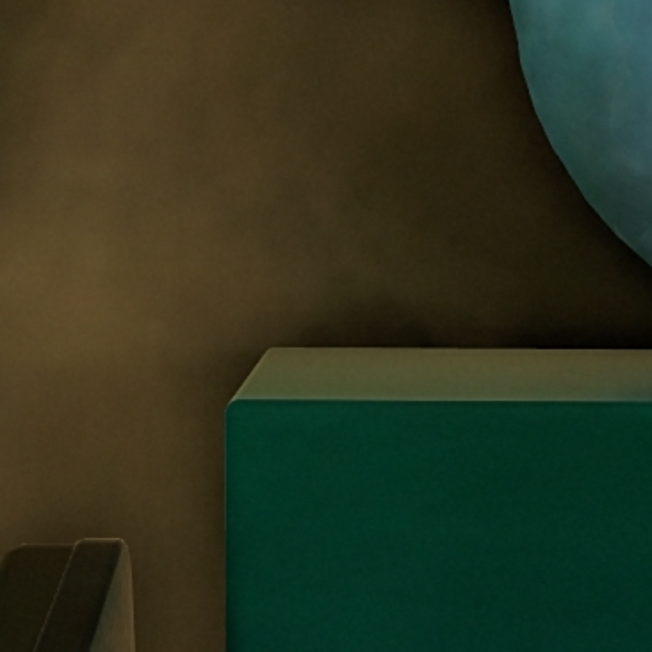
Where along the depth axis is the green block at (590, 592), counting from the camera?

75 millimetres

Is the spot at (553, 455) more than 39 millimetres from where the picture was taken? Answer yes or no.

yes

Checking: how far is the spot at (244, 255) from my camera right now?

106 millimetres

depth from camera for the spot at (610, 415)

74 millimetres

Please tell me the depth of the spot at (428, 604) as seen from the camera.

75 millimetres

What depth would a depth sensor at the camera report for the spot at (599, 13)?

77 millimetres

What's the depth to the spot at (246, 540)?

75 millimetres

